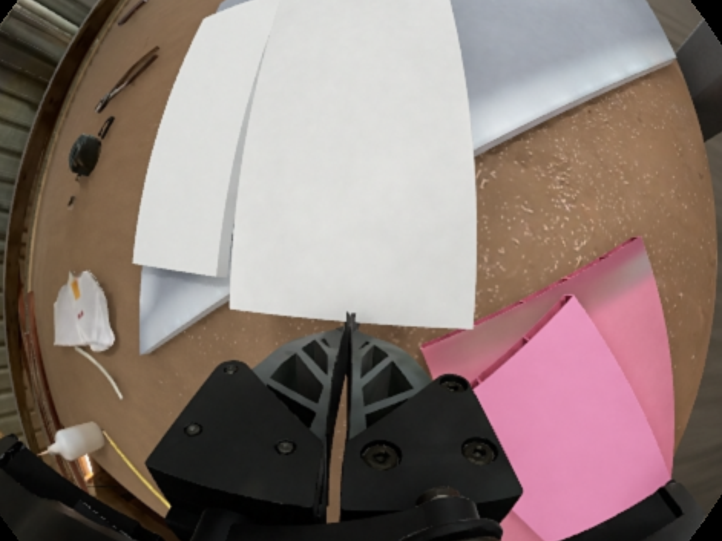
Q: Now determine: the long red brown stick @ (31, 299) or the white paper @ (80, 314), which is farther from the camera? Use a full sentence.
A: Of the long red brown stick @ (31, 299) and the white paper @ (80, 314), the more distant from the viewpoint is the long red brown stick.
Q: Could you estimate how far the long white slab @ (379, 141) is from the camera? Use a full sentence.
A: The range from the camera to the long white slab @ (379, 141) is 11.4 centimetres.
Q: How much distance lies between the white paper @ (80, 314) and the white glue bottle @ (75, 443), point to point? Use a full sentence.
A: The estimated distance from the white glue bottle @ (75, 443) to the white paper @ (80, 314) is 21.8 centimetres.
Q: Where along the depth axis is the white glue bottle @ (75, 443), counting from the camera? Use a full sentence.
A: The white glue bottle @ (75, 443) is at a depth of 25.7 centimetres.
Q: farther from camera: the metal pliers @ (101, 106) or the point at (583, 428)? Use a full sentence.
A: Of the pair the metal pliers @ (101, 106) and the point at (583, 428), the one farther out is the metal pliers @ (101, 106).
